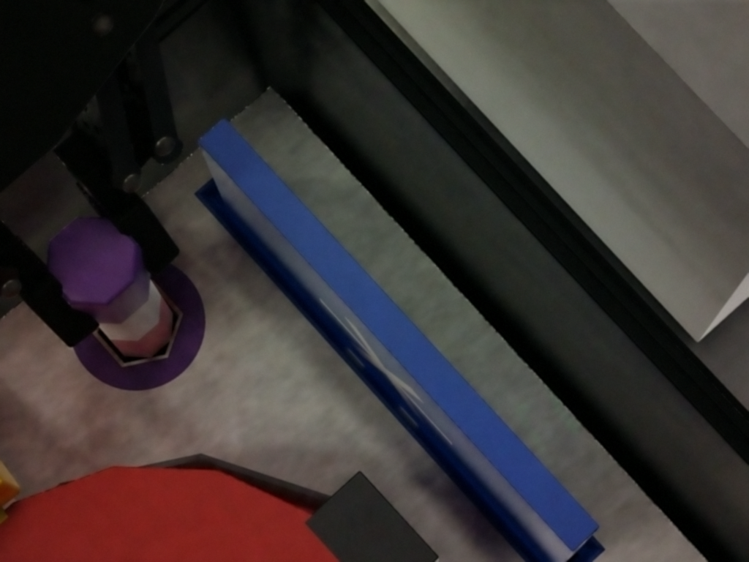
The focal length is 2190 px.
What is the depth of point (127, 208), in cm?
45.7
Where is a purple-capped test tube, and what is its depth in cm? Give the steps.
Position in the image: (115, 287)
Edge pixels: (84, 312), (143, 261)
Apparent span = √((143 − 84)² + (312 − 261)²) = 78 px
Real span ≈ 1.6 cm
Distance = focal length × real span ÷ apparent span = 2190 × 1.6 ÷ 78 = 44.9 cm
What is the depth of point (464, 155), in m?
0.476
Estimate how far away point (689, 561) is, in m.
0.514
